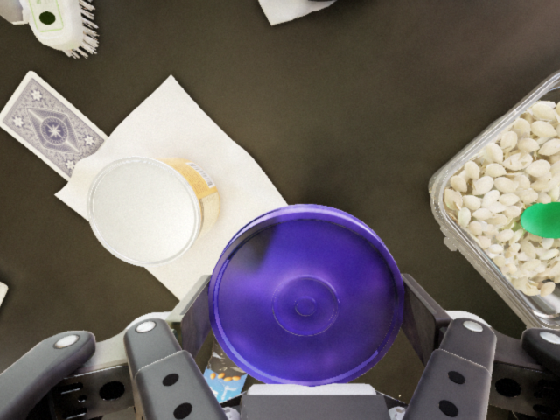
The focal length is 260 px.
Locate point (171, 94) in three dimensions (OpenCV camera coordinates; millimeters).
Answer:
(-98, -104, 244)

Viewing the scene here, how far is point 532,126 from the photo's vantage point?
0.596 ft

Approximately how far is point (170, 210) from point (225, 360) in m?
0.179

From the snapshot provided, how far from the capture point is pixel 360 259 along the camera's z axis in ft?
0.354

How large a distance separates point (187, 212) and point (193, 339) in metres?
0.122

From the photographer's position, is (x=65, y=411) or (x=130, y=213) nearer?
(x=65, y=411)

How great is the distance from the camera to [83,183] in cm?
26.2

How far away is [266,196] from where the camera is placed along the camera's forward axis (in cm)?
25.4

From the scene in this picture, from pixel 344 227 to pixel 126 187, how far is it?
0.175 meters

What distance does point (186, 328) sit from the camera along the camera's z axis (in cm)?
9.3

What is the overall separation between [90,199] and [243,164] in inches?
4.80

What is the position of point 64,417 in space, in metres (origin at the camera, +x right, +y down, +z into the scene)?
(-0.057, 0.056, 0.074)

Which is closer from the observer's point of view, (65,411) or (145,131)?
(65,411)

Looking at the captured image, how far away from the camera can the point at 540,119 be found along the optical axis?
0.180 metres

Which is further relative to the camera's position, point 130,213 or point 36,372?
point 130,213

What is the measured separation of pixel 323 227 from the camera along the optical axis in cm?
10.6

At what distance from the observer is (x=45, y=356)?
0.071 meters
